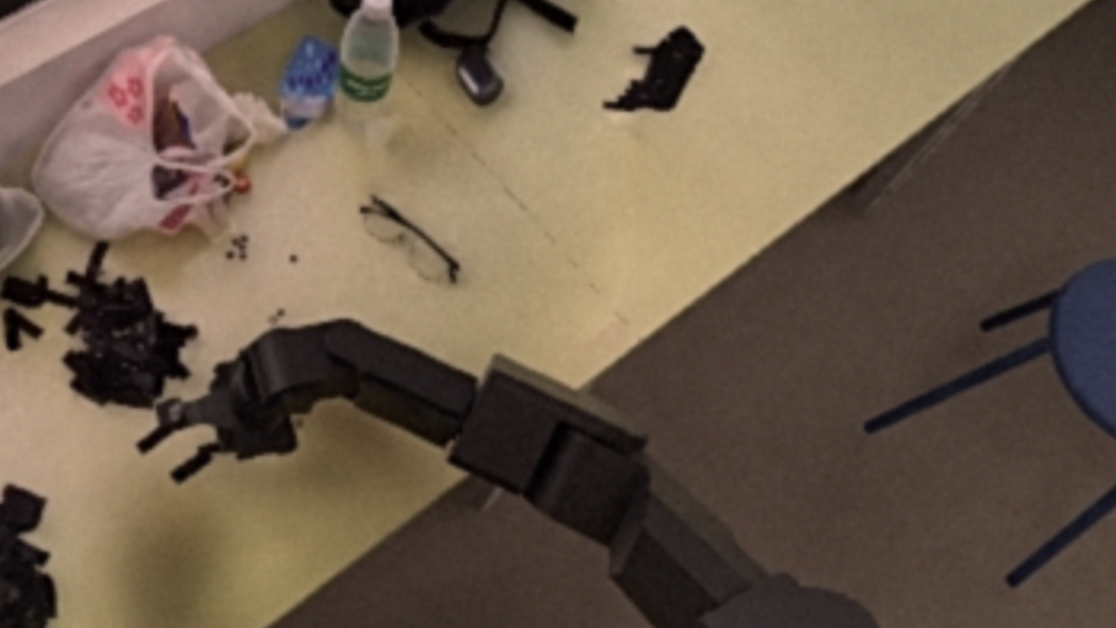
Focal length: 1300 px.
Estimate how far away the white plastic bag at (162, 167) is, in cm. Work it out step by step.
Actual size ~ 22.6 cm
Opposite edges: (83, 97), (232, 229)
Size in pixels = sqrt((232 - 83)**2 + (229 - 97)**2) = 199 px
Depth = focal length * actual size / size in pixels = 1300 * 22.6 / 199 = 147.6 cm
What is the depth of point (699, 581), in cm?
100.4
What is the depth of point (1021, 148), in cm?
265.9
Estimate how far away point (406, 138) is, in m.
1.611
